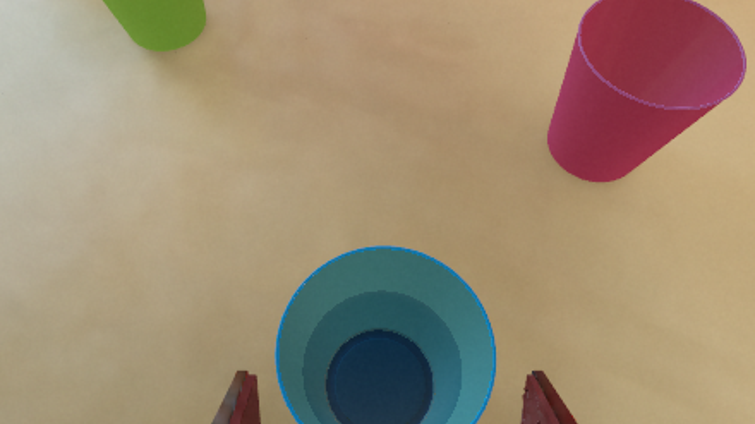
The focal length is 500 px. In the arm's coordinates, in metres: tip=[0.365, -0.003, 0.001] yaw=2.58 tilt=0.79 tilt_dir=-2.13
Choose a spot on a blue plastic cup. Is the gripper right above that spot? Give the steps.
Blue plastic cup: at (371, 325)
Spot straight below the gripper: (385, 413)
Gap right in the picture ≈ -0.005 m
Gap up in the picture ≈ 0.036 m
Picture right, in the arm's axes = (cos(yaw), sin(yaw)) = (cos(2.58), sin(2.58)) = (-0.846, 0.533)
Picture up, in the arm's axes = (-sin(yaw), cos(yaw)) = (-0.533, -0.846)
Move = gap right × picture right + gap up × picture up = -0.005 × (-0.846, 0.533) + 0.036 × (-0.533, -0.846) = (-0.015, -0.033) m
Target = tip + move = (0.365, -0.003) + (-0.015, -0.033) = (0.350, -0.036) m
Distance to move = √((-0.015)² + (-0.033)²) = 0.036 m
Lined up (within 0.02 m)? 0.036 ≥ 0.02, so no
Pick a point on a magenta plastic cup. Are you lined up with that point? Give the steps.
Magenta plastic cup: at (627, 66)
Spot straight below the gripper: (385, 413)
Gap right in the picture ≈ 0.144 m
Gap up in the picture ≈ 0.188 m
Picture right, in the arm's axes = (cos(yaw), sin(yaw)) = (cos(2.58), sin(2.58)) = (-0.846, 0.533)
Picture up, in the arm's axes = (-sin(yaw), cos(yaw)) = (-0.533, -0.846)
Move = gap right × picture right + gap up × picture up = 0.144 × (-0.846, 0.533) + 0.188 × (-0.533, -0.846) = (-0.222, -0.082) m
Target = tip + move = (0.365, -0.003) + (-0.222, -0.082) = (0.143, -0.085) m
Distance to move = √((-0.222)² + (-0.082)²) = 0.237 m
Lined up (within 0.02 m)? 0.237 ≥ 0.02, so no
